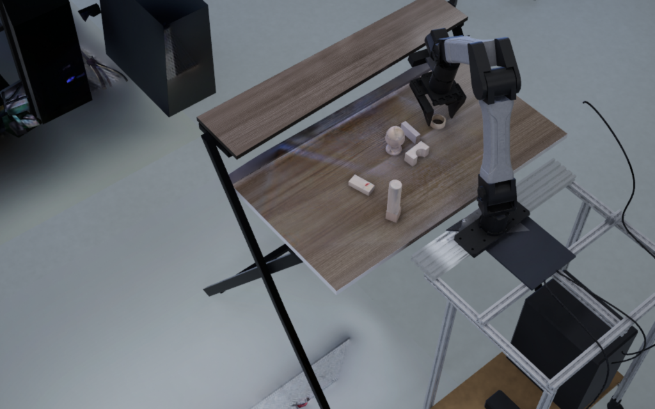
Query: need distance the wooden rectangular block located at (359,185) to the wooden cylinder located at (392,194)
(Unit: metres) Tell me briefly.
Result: roughly 0.15m
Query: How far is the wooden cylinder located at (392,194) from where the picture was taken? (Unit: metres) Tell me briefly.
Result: I'd estimate 2.18m.
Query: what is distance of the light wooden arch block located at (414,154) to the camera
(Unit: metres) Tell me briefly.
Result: Roughly 2.36m from the viewpoint.
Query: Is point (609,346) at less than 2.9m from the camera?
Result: Yes
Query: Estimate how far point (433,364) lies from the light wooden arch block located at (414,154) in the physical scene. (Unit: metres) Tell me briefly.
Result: 0.54m
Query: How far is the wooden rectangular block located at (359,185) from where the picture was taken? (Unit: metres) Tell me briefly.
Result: It's 2.30m away.
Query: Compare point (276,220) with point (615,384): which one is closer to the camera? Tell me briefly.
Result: Point (276,220) sits closer.
